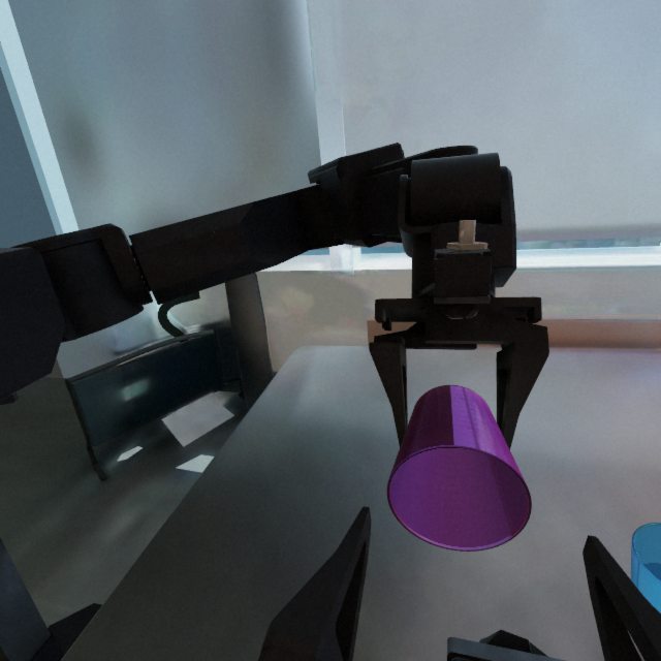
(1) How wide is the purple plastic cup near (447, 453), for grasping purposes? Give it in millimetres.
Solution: 74
